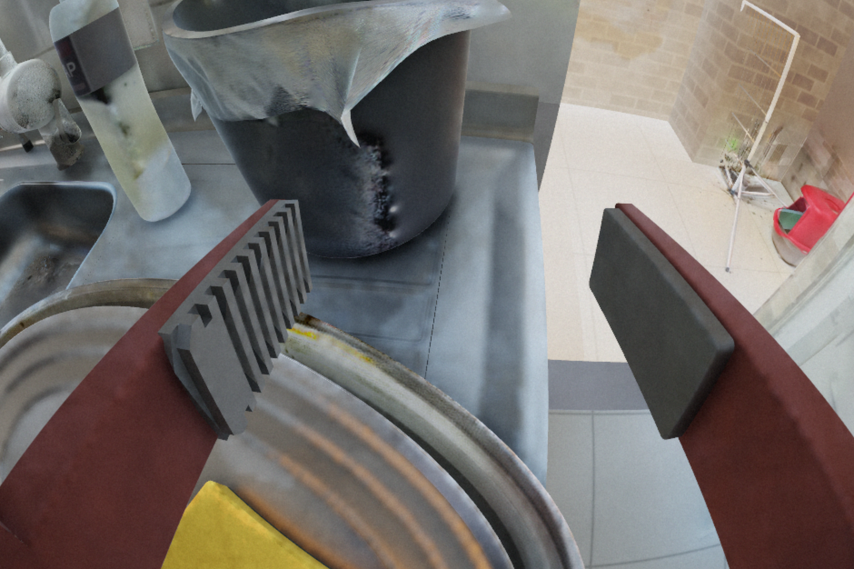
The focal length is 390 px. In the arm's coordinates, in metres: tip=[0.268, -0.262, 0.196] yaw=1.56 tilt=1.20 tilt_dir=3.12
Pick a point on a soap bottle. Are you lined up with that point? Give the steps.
Soap bottle: pixel (106, 88)
Going straight down, the gripper lands at: (441, 421)
Offset right in the picture ≈ -0.249 m
Offset up in the picture ≈ 0.160 m
Picture right, in the arm's axes = (cos(yaw), sin(yaw)) = (cos(1.56), sin(1.56)) = (0.011, 1.000)
Picture up, in the arm's axes = (-sin(yaw), cos(yaw)) = (-1.000, 0.011)
Move = offset right * picture right + offset up * picture up = -0.249 * (0.011, 1.000) + 0.160 * (-1.000, 0.011) = (-0.163, -0.247) m
Target = tip + move = (0.268, -0.262) + (-0.163, -0.247) = (0.105, -0.509) m
Distance to move = sqrt((-0.163)^2 + (-0.247)^2) = 0.296 m
Lined up (within 0.02 m)? 0.296 >= 0.02, so no
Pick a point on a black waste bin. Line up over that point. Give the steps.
Black waste bin: pixel (318, 81)
Going straight down, the gripper lands at: (441, 421)
Offset right in the picture ≈ -0.053 m
Offset up in the picture ≈ 0.094 m
Picture right, in the arm's axes = (cos(yaw), sin(yaw)) = (cos(1.56), sin(1.56)) = (0.011, 1.000)
Picture up, in the arm's axes = (-sin(yaw), cos(yaw)) = (-1.000, 0.011)
Move = offset right * picture right + offset up * picture up = -0.053 * (0.011, 1.000) + 0.094 * (-1.000, 0.011) = (-0.095, -0.052) m
Target = tip + move = (0.268, -0.262) + (-0.095, -0.052) = (0.173, -0.314) m
Distance to move = sqrt((-0.095)^2 + (-0.052)^2) = 0.108 m
Lined up before moving (within 0.02 m)? 0.108 >= 0.02, so no
